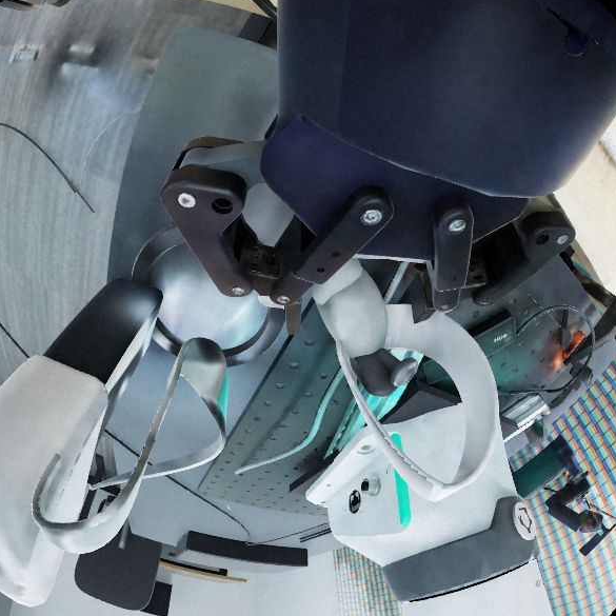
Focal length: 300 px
1. Is the white curved band at [366, 339] located more distant from the camera compared to pixel [312, 180]?
A. No B. Yes
B. Yes
2. Pixel [181, 381]: less than 30 cm from camera?
A. Yes B. No
A. Yes
3. Give me the depth of pixel [239, 515].
A. 72.6 cm B. 44.9 cm C. 190.3 cm D. 117.5 cm
B. 44.9 cm
4. Can you tell how far pixel [493, 263] is from the camera?
A. 8.4 cm B. 11.9 cm
B. 11.9 cm
5. i need the depth for pixel [350, 205]
A. 7.4 cm B. 12.7 cm
A. 7.4 cm
6. Camera-to-pixel [361, 301] range?
A. 9.3 cm B. 6.0 cm C. 14.5 cm D. 3.8 cm
C. 14.5 cm
7. Tell me how far into the scene pixel [175, 433] sits, measured from the camera.
A. 51.4 cm B. 28.9 cm
B. 28.9 cm
